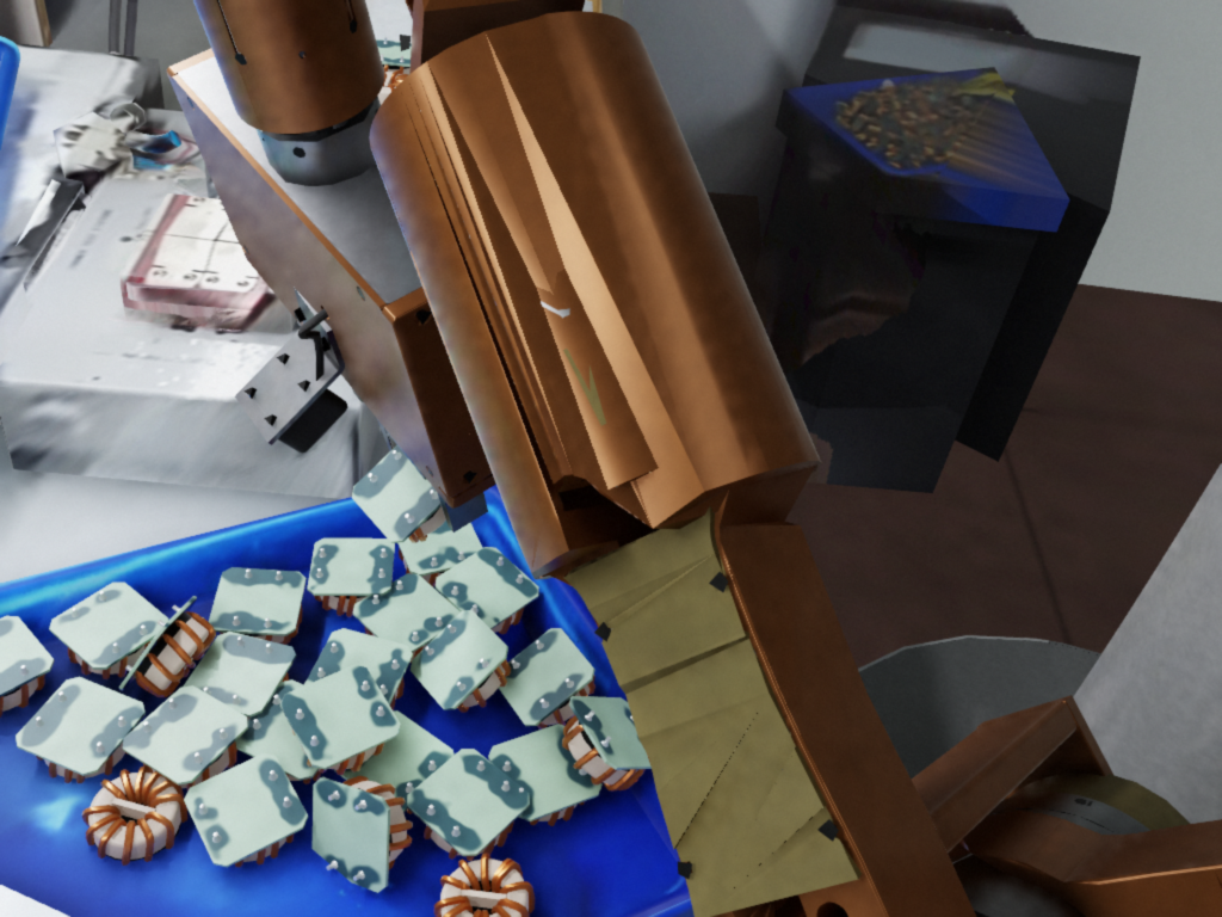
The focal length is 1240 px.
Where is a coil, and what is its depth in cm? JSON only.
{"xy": [221, 814], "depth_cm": 45.4}
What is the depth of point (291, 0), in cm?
31.2
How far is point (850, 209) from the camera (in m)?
1.56
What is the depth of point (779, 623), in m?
0.22
